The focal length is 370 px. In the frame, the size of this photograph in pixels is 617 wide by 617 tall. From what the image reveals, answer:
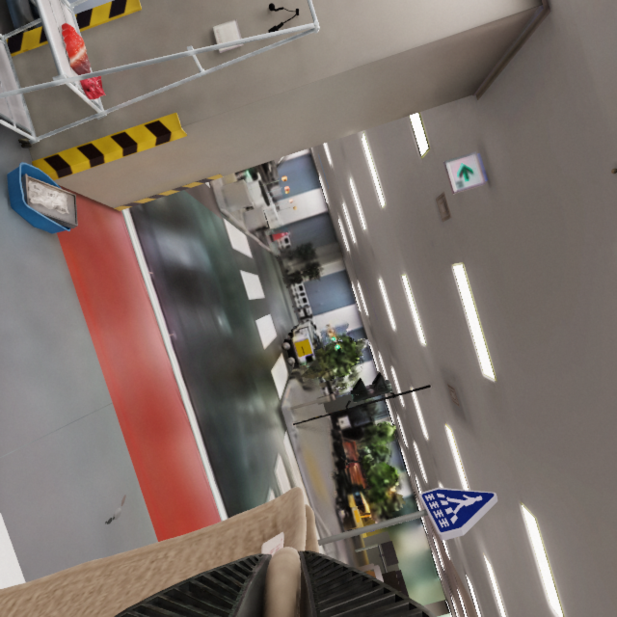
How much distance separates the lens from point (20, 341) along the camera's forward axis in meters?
1.503

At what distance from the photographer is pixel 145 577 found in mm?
184

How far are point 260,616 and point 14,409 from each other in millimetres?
1702

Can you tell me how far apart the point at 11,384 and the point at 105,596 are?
160.3cm

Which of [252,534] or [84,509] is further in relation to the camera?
[84,509]

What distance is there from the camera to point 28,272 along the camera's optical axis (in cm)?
165.7

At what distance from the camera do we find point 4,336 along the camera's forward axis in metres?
1.434

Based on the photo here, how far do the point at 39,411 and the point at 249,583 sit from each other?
1787mm

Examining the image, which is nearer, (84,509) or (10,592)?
(10,592)

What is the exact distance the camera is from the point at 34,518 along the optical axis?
1328 mm

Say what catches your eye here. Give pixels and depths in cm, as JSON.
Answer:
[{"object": "rack", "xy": [191, 52], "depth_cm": 157.1}]

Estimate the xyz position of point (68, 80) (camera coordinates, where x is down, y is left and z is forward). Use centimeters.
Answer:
(-94.1, 98.8, 152.5)

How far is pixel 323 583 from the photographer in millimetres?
95

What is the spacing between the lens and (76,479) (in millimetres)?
1570

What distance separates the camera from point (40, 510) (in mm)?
1360

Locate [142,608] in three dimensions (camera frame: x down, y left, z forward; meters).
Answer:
(0.070, 0.039, 0.086)

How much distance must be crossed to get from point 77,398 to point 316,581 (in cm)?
197.7

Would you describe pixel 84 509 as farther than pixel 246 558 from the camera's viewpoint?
Yes
